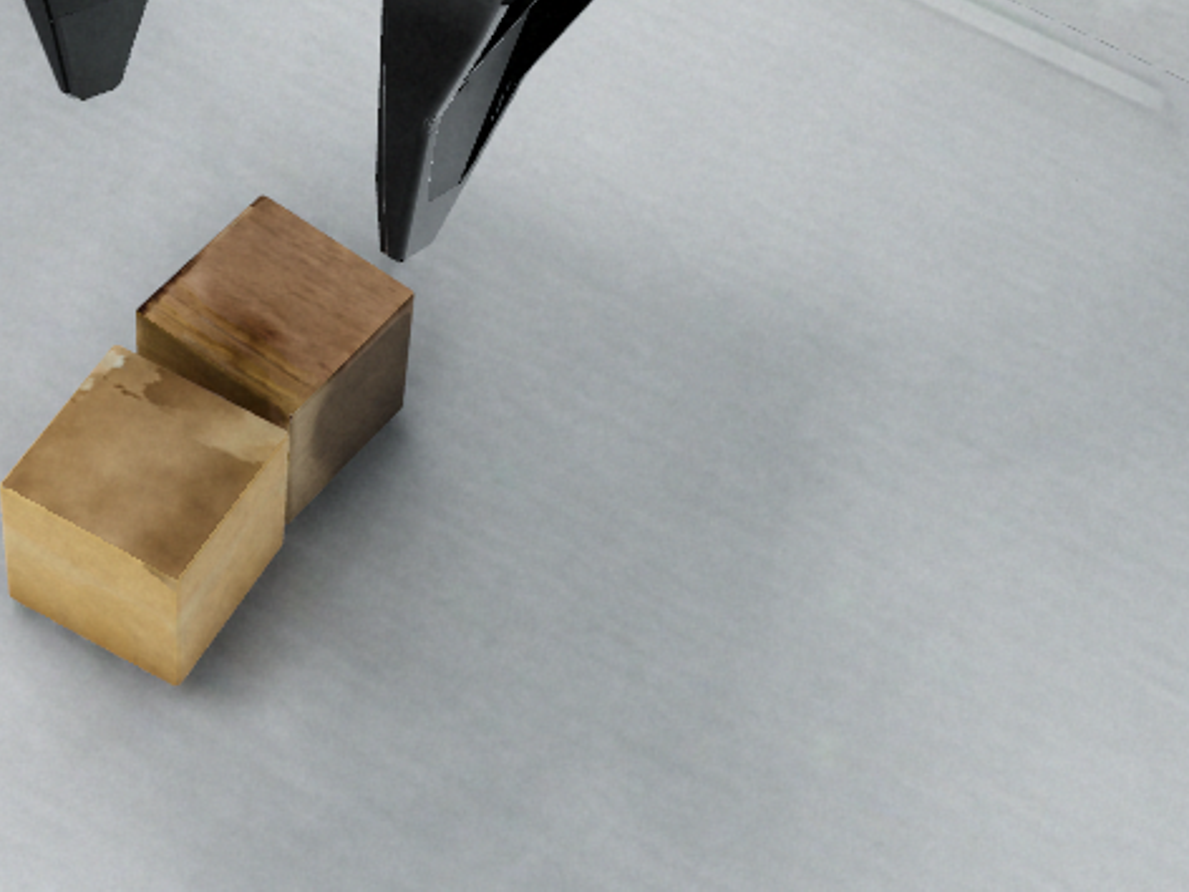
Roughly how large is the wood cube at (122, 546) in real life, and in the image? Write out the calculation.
True size ≈ 3.9 cm
Opposite edges: (77, 632), (207, 390)
Apparent size = √((207 − 77)² + (632 − 390)²) = 275 px
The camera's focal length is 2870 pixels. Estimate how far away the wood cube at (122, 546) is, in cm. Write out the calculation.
Distance from the camera = focal length × true size / apparent size = 2870 × 3.9 / 275 = 40.7 cm
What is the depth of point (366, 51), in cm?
48.2
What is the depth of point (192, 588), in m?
0.388
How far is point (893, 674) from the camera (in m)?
0.417
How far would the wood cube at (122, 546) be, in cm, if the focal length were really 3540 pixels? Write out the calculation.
Distance from the camera = focal length × true size / apparent size = 3540 × 3.9 / 275 = 50.2 cm
